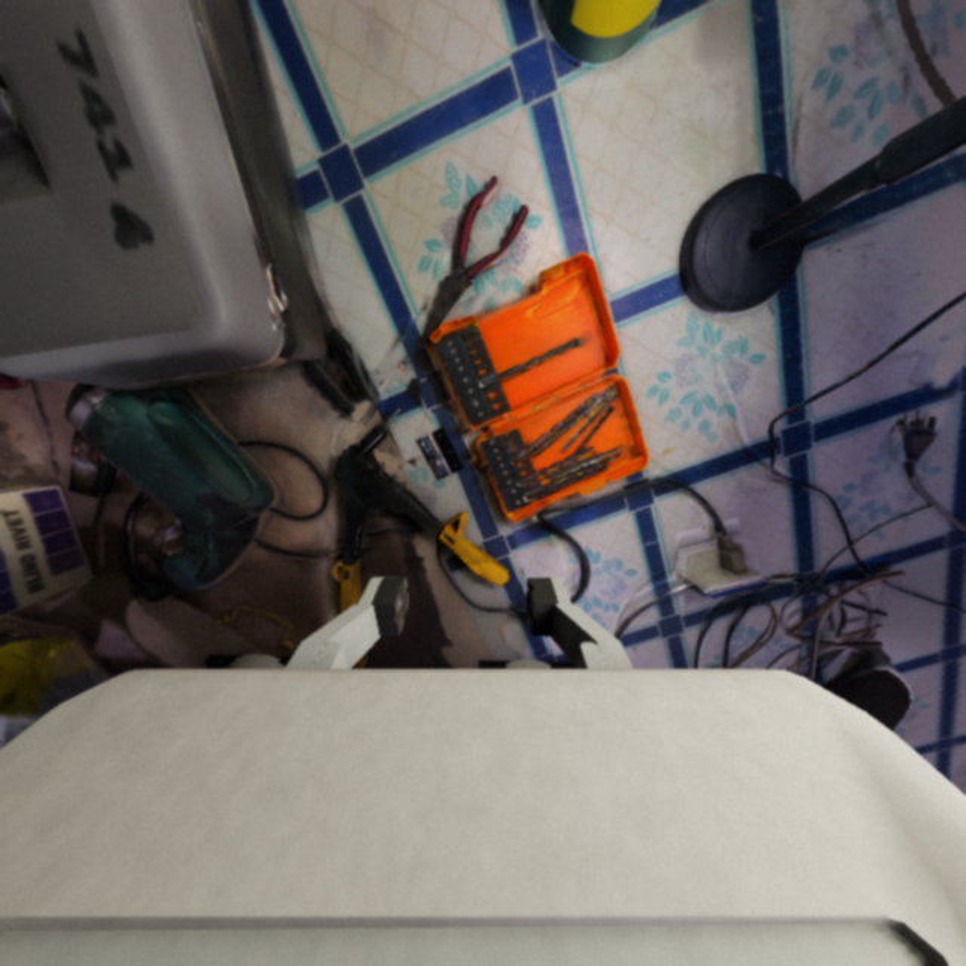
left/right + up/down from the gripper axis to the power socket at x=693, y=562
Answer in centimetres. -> Move 31.7 centimetres right and 17.4 centimetres down.
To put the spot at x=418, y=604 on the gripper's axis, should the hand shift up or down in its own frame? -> The gripper should go down.
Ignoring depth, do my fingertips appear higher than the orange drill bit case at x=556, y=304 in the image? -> No.
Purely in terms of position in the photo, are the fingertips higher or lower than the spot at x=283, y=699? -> The fingertips are higher in the photo.
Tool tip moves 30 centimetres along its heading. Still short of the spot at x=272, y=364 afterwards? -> No
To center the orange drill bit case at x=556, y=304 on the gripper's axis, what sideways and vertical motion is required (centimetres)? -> It's 9.6 centimetres right and 16.2 centimetres up.
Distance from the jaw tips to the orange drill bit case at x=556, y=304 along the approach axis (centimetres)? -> Approximately 29.8 centimetres.
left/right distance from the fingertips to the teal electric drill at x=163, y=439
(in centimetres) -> About 33.6 centimetres left.
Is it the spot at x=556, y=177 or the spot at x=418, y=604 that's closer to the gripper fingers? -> Closest is the spot at x=418, y=604.
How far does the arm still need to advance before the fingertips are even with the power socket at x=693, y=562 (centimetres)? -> Close to 23.3 centimetres.
